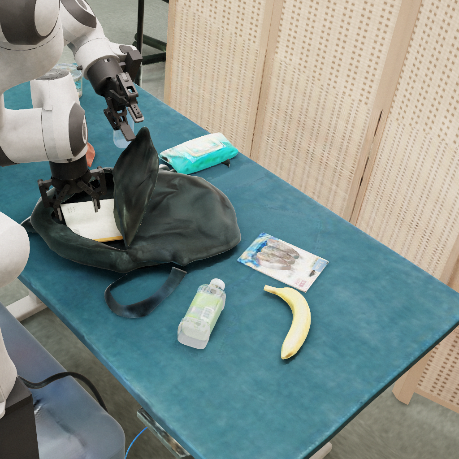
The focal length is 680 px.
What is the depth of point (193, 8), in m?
2.42
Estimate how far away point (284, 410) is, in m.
1.20
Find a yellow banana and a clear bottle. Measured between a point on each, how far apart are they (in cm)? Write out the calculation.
Yellow banana: at (303, 322), depth ≈ 132.5 cm
Clear bottle: at (212, 306), depth ≈ 130.5 cm
Difference in the image plane ≈ 18.1 cm
Depth difference = 132.5 - 130.5 = 2.0 cm
Total distance = sqrt(difference in the image plane^2 + depth difference^2) = sqrt(18.1^2 + 2.0^2) = 18.2 cm
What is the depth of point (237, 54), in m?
2.36
